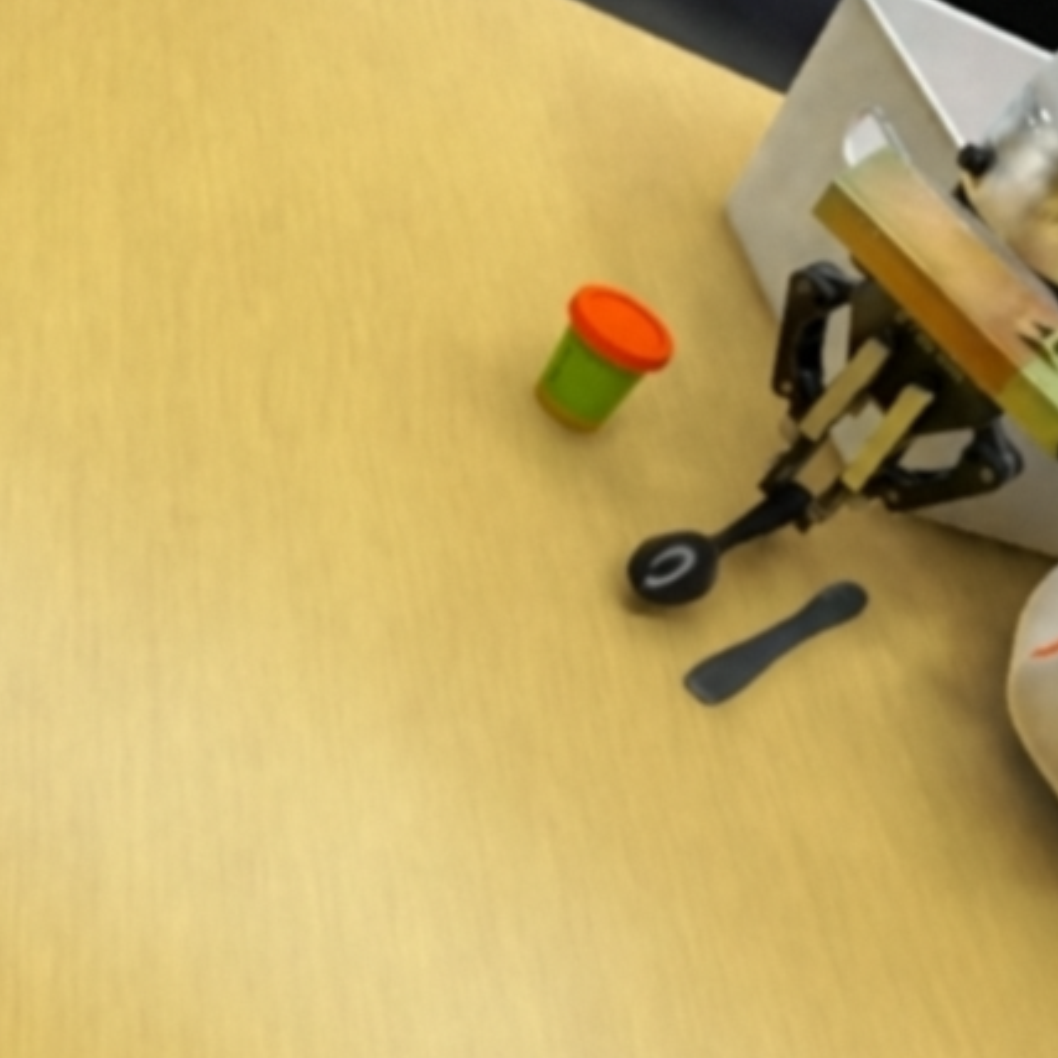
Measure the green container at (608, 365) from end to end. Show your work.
Actual span ≈ 6.7 cm
Edge pixels: (542, 407), (645, 304)
Apparent span = √((645 − 542)² + (407 − 304)²) = 146 px
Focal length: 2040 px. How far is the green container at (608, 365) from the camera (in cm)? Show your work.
Distance = focal length × actual span ÷ apparent span = 2040 × 6.7 ÷ 146 = 93.6 cm
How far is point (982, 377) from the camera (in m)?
0.776
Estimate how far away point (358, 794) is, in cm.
69.3
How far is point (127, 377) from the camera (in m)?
0.790
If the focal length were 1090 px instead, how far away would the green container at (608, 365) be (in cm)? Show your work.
Distance = focal length × actual span ÷ apparent span = 1090 × 6.7 ÷ 146 = 50.0 cm
